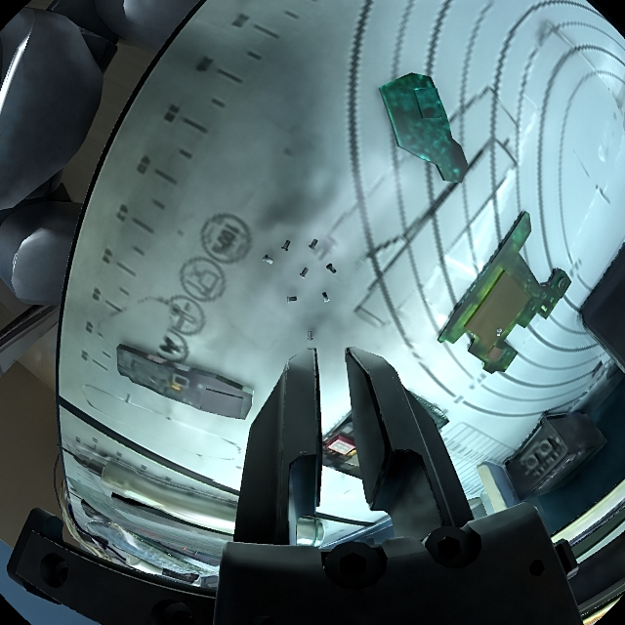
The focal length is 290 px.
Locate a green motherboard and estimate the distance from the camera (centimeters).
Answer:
(502, 285), 10.0 centimeters

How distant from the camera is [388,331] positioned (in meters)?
0.113

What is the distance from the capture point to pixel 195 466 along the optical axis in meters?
0.156

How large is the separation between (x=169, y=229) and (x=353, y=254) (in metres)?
0.065

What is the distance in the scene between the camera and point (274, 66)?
67 mm

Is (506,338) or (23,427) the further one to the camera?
(23,427)

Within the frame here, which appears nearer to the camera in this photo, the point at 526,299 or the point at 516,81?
the point at 516,81

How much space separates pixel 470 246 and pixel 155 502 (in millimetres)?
237

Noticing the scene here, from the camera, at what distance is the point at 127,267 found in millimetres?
96

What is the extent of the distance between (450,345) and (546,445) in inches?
5.08

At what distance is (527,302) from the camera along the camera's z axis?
0.345 ft

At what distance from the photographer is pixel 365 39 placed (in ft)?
0.205

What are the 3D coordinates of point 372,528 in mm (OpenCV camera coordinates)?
(55, 199, 211)

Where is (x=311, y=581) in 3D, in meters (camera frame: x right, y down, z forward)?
(0.000, 0.023, 0.017)

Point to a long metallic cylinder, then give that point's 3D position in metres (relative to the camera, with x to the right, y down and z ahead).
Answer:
[174,504], at (-0.096, 0.133, 0.154)

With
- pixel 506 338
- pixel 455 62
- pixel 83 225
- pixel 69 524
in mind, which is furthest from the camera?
pixel 69 524

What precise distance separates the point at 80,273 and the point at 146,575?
0.117m

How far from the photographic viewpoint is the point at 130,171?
79mm

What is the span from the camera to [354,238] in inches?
3.74

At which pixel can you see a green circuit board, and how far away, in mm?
(421,131), 75 mm

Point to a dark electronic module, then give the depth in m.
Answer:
(137, 366), 0.113 m
